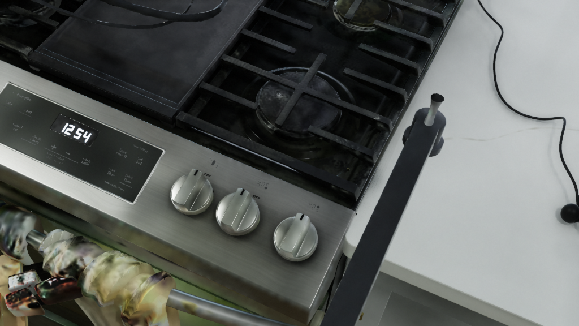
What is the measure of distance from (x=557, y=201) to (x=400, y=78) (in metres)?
0.282

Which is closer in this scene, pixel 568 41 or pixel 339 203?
pixel 339 203

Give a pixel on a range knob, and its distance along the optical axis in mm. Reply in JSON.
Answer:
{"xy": [186, 197], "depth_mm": 822}

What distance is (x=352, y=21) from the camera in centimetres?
107.5

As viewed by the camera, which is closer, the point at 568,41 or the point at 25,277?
the point at 25,277

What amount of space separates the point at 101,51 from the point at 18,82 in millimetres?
119

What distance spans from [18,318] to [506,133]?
72.0 cm

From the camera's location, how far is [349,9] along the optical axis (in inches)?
40.92

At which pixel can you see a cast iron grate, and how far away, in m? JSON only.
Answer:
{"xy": [361, 153], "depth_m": 0.880}

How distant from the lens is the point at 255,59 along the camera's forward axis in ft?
3.399

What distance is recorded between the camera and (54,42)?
971mm

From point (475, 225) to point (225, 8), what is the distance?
0.484m

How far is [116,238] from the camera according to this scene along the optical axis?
103.7 centimetres

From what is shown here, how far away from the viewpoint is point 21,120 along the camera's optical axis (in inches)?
36.18

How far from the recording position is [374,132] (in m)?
0.938

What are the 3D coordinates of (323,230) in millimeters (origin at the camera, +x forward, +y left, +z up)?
(836, -41, -82)

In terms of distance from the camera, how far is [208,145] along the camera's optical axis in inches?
35.32

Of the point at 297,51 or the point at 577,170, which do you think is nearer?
the point at 577,170

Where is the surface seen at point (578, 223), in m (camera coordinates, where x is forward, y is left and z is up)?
(0.866, -0.364, -0.077)
